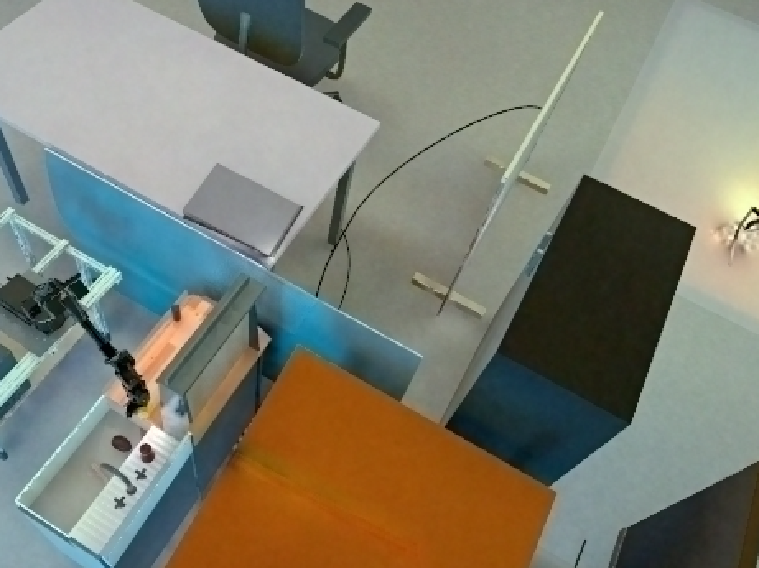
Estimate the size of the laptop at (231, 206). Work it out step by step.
Actual span ≈ 31.1 cm
Edge pixels: (197, 189), (287, 234)
Span in pixels = √((287 − 197)² + (234 − 189)²) = 101 px
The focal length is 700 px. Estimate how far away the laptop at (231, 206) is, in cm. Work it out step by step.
Distance = focal length × actual span / span in pixels = 700 × 31.1 / 101 = 215.5 cm
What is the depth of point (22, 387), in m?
2.25
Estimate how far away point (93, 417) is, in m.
1.93
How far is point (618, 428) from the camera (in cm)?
168.7
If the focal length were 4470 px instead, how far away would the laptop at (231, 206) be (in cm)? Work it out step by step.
Distance = focal length × actual span / span in pixels = 4470 × 31.1 / 101 = 1376.4 cm
